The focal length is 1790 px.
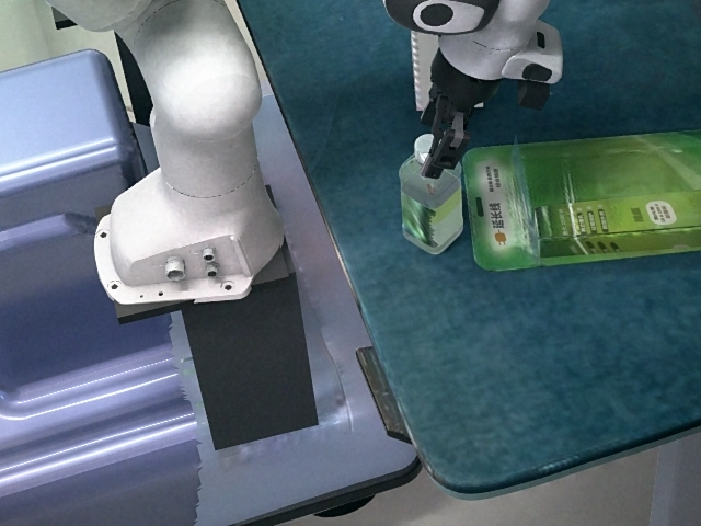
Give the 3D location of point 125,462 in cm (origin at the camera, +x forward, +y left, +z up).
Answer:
(236.5, 29.7, -26.4)

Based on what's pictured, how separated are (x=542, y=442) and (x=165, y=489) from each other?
2.193ft

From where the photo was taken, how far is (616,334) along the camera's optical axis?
79.07 inches

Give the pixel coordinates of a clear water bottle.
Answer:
(440, 228)

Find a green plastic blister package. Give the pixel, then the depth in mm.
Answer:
(543, 176), 2102 mm

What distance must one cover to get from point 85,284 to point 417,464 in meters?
0.569

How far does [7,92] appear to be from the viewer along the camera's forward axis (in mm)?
2260

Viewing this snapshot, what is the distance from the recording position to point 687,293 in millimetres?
2037

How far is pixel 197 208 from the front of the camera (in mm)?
1994

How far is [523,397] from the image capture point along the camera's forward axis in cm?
196.6

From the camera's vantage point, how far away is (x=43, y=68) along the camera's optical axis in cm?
228.2

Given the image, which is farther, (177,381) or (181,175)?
(177,381)

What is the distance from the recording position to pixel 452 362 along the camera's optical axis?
2.001 m

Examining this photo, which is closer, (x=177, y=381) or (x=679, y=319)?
(x=679, y=319)

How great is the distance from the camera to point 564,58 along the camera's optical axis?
2272 millimetres

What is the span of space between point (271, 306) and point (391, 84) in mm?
339

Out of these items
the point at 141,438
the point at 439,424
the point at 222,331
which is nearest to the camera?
the point at 439,424

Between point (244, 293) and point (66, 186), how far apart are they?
0.293 m

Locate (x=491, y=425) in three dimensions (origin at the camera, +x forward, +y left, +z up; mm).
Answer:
(1946, -153, -177)
